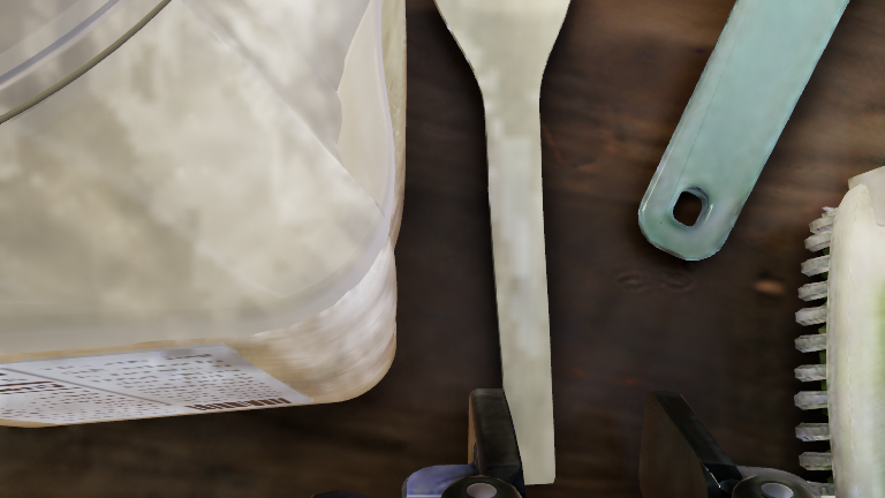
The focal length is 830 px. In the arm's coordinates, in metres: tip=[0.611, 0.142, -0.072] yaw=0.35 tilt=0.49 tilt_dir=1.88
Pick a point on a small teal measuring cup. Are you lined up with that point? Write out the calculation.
Small teal measuring cup: at (727, 99)
Going straight down, the gripper lands at: (554, 435)
Error right in the picture ≈ 0.038 m
Error up in the picture ≈ 0.075 m
Picture right, in the arm's axes = (cos(yaw), sin(yaw)) = (cos(0.35), sin(0.35)) = (0.939, 0.343)
Picture up, in the arm's axes = (-sin(yaw), cos(yaw)) = (-0.343, 0.939)
Move = error right × picture right + error up × picture up = 0.038 × (0.939, 0.343) + 0.075 × (-0.343, 0.939) = (0.010, 0.083) m
New position = tip + move = (0.611, 0.142) + (0.010, 0.083) = (0.621, 0.225) m
Length of the move = √(0.010² + 0.083²) = 0.084 m
Lined up (within 0.02 m)? 0.084 ≥ 0.02, so no
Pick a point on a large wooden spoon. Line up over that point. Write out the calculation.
Large wooden spoon: at (513, 44)
Going straight down, the gripper lands at: (554, 435)
Error right in the picture ≈ -0.010 m
Error up in the picture ≈ 0.093 m
Picture right, in the arm's axes = (cos(yaw), sin(yaw)) = (cos(0.35), sin(0.35)) = (0.939, 0.343)
Picture up, in the arm's axes = (-sin(yaw), cos(yaw)) = (-0.343, 0.939)
Move = error right × picture right + error up × picture up = -0.010 × (0.939, 0.343) + 0.093 × (-0.343, 0.939) = (-0.041, 0.084) m
New position = tip + move = (0.611, 0.142) + (-0.041, 0.084) = (0.570, 0.226) m
Length of the move = √((-0.041)² + 0.084²) = 0.093 m
Lined up before the move (within 0.02 m)? 0.093 ≥ 0.02, so no
